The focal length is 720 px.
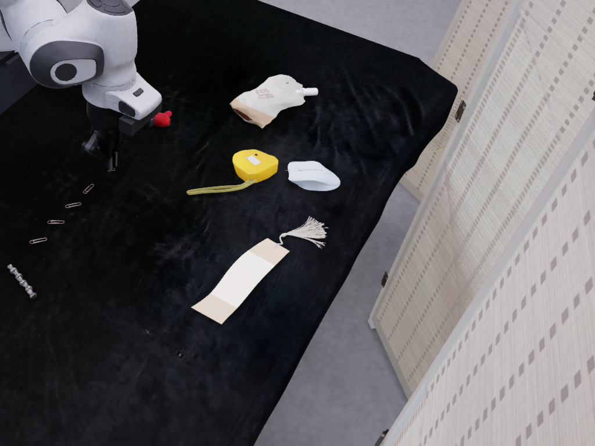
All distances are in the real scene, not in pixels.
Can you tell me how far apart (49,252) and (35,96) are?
1.412ft

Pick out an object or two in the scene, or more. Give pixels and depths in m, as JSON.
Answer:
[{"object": "white bookmark", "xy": [219, 309], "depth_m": 1.184}, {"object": "white computer mouse", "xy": [310, 177], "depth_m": 1.413}, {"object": "white spouted pouch", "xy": [287, 90], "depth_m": 1.619}, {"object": "tape measure", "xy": [256, 167], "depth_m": 1.400}]

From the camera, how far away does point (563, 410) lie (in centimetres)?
46.1

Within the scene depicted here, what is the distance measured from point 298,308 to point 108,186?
0.429 meters

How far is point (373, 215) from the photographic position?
1415 mm

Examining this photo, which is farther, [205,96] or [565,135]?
[205,96]

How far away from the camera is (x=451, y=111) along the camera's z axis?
2272 mm

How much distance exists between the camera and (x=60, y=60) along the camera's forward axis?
106.8 centimetres

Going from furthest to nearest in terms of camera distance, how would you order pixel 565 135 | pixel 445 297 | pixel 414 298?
pixel 414 298, pixel 445 297, pixel 565 135

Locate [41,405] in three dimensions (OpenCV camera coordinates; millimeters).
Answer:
(-363, 258, 1020)

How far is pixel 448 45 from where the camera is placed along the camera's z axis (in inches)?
86.90

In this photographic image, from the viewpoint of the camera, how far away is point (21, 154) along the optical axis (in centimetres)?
135.7

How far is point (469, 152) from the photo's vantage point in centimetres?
155.5

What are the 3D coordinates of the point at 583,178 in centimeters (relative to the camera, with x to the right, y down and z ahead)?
(21.4, -3.3, 54.0)

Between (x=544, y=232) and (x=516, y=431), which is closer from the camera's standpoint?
(x=516, y=431)

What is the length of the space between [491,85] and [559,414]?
3.565ft

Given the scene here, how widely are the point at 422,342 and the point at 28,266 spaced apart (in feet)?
3.433

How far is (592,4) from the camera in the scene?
1178 millimetres
